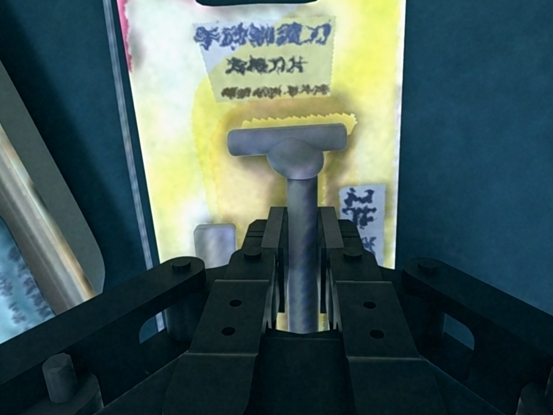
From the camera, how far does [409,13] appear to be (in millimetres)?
166

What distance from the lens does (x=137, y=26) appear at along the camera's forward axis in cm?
13.8

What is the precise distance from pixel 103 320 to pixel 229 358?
37mm

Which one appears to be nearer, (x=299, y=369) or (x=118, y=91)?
(x=299, y=369)

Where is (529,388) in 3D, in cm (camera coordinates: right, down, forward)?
(4.7, 3.4, 7.9)

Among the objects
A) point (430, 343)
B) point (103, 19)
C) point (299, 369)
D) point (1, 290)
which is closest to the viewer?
point (299, 369)

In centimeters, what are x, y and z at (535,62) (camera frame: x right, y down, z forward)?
(10.4, -5.8, 17.0)

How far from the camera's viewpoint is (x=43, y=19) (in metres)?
0.174

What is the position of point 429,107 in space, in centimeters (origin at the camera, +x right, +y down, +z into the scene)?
(6.4, -4.2, 17.8)

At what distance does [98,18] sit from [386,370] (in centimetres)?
17.4

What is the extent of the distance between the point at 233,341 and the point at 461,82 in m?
0.150

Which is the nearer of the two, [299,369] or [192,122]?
[299,369]

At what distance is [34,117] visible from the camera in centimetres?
18.9

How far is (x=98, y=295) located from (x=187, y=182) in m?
0.066

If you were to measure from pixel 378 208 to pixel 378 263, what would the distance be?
23 millimetres

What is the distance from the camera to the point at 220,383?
62mm

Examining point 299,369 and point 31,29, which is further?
point 31,29

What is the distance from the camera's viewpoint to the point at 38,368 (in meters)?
0.078

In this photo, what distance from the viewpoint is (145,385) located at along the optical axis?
73 millimetres

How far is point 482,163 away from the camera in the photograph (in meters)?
0.186

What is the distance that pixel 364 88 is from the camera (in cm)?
14.1

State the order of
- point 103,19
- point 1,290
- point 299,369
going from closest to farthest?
1. point 299,369
2. point 1,290
3. point 103,19

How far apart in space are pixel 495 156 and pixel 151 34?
14.7cm
